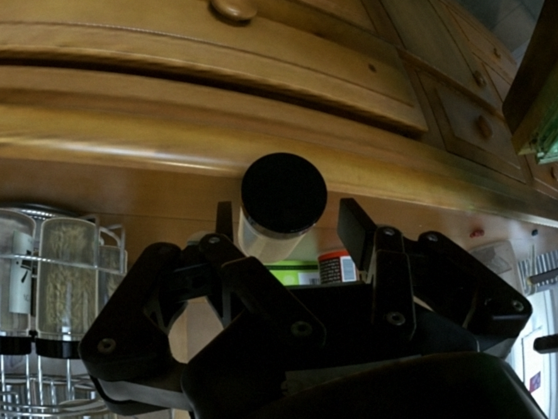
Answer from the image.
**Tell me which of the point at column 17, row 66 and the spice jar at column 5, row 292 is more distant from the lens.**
the point at column 17, row 66

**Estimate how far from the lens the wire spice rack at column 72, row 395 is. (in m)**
approximately 0.212 m

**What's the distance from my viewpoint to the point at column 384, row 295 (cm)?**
approximately 8.9 cm

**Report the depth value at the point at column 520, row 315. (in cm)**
approximately 8.4 cm

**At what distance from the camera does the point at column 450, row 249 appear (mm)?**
approximately 121 mm

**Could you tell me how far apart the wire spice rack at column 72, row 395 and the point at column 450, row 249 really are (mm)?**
approximately 293 mm

